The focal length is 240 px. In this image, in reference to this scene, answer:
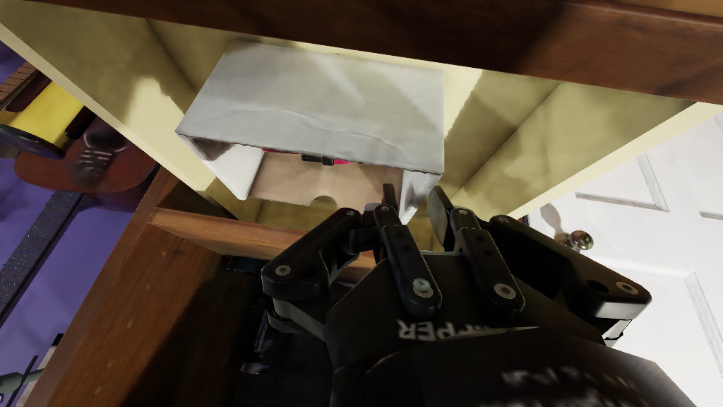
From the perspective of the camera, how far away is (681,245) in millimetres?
675

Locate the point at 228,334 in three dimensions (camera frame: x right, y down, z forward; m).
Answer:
(-0.226, 0.223, 0.405)

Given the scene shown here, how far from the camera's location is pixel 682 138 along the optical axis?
86.2 centimetres

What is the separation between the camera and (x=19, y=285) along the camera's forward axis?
0.402 meters

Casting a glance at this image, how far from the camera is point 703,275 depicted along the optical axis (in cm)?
64.2

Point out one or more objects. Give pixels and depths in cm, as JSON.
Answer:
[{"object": "white open box", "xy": [238, 110], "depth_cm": 13.4}]

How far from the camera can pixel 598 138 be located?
123mm

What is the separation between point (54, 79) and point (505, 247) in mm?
251

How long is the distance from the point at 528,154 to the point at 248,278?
1.537 ft

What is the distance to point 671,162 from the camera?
797 mm

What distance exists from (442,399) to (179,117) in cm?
25.0

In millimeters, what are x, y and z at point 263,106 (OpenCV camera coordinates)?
(-56, -56, 137)

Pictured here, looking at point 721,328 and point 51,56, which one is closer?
point 51,56

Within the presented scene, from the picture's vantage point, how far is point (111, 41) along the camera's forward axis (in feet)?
0.460

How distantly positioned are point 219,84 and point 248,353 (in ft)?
1.465

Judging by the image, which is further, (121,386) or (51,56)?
(121,386)

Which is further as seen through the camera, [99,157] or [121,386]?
[99,157]

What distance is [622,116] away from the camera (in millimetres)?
113
